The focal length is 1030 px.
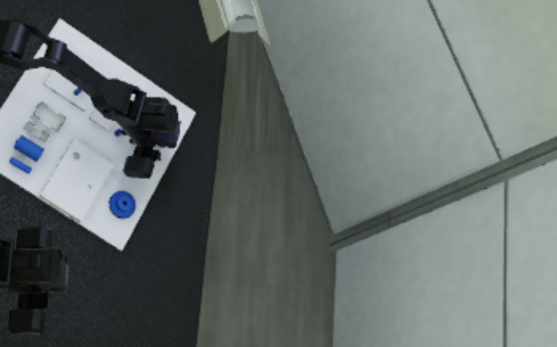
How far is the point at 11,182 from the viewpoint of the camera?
7.072ft

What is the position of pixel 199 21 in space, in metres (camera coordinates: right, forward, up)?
(-0.191, 2.479, 0.368)

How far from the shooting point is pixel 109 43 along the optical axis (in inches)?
92.28

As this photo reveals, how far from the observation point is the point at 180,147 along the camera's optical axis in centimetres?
237.3

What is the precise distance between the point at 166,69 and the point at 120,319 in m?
0.59

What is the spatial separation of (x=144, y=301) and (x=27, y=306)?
487 mm

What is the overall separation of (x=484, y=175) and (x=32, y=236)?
126.6 cm

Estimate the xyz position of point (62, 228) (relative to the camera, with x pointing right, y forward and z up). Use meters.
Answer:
(-0.460, 2.188, -0.117)

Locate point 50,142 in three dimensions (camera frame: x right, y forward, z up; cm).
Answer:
(-49.4, 221.1, 6.7)

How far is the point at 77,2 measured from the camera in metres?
2.33

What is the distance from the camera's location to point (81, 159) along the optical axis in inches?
87.57

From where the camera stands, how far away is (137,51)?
2376 millimetres

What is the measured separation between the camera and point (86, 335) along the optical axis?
2.16m

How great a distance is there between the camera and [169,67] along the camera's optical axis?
240.8 cm

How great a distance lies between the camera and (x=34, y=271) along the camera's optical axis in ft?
5.44
